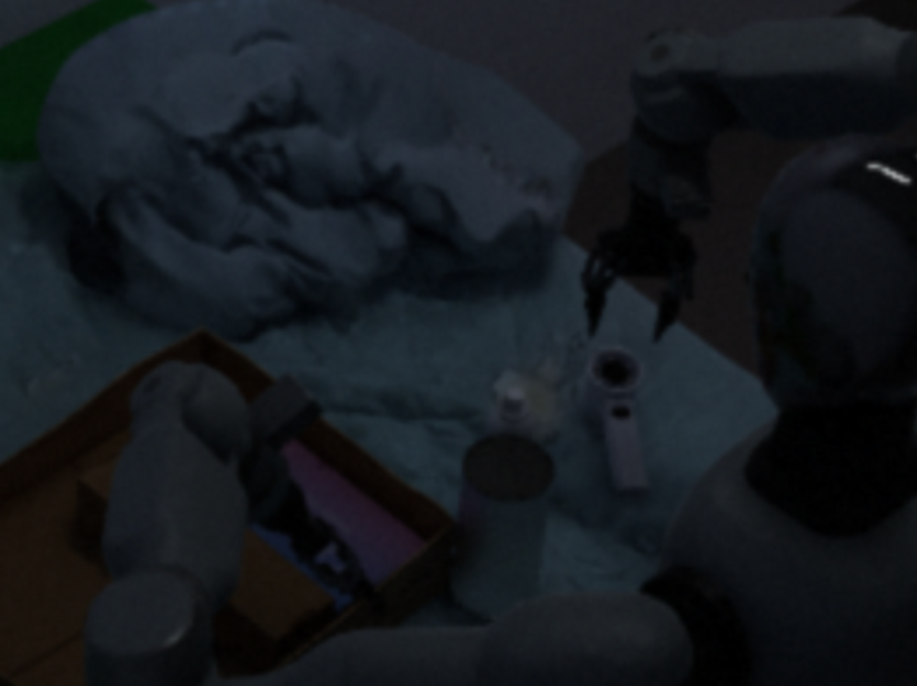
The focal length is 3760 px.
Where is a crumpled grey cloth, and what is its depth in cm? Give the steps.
Position in the image: (425, 155)
Endpoints: (59, 203), (534, 108)
Apparent size = √((534 - 59)² + (203 - 108)²) = 484 px
Real size ≈ 51.3 cm
Depth = focal length × real size / apparent size = 3760 × 51.3 / 484 = 398.5 cm
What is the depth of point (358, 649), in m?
2.692
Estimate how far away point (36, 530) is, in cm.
347.8
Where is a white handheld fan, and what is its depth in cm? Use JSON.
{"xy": [621, 379], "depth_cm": 365.6}
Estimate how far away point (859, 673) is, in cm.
267.9
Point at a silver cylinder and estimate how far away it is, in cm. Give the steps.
Position in the image: (526, 477)
Endpoints: (455, 521), (545, 532)
Apparent size = √((545 - 455)² + (532 - 521)²) = 91 px
Real size ≈ 8.2 cm
Depth = focal length × real size / apparent size = 3760 × 8.2 / 91 = 338.8 cm
